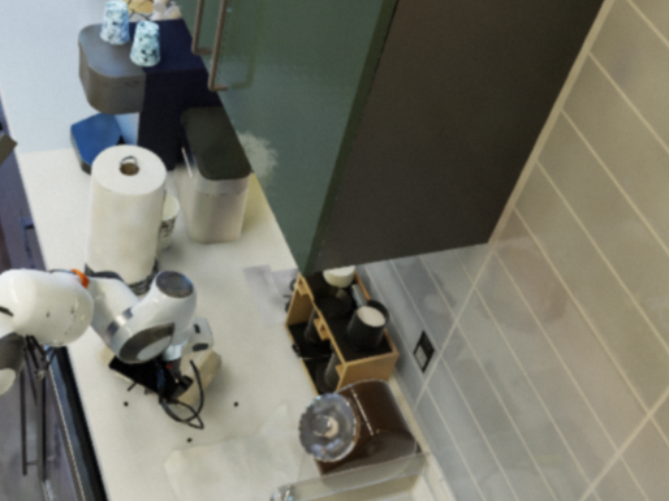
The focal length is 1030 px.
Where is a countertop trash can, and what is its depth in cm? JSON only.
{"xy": [202, 145], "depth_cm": 233.6}
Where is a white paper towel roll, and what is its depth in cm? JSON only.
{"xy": [130, 255], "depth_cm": 218.0}
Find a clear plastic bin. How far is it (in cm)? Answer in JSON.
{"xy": [388, 496], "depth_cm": 206.0}
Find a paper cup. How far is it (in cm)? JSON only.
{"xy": [113, 9], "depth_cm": 229.4}
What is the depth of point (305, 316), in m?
2.295
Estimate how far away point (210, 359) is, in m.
2.126
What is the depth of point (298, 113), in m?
1.529
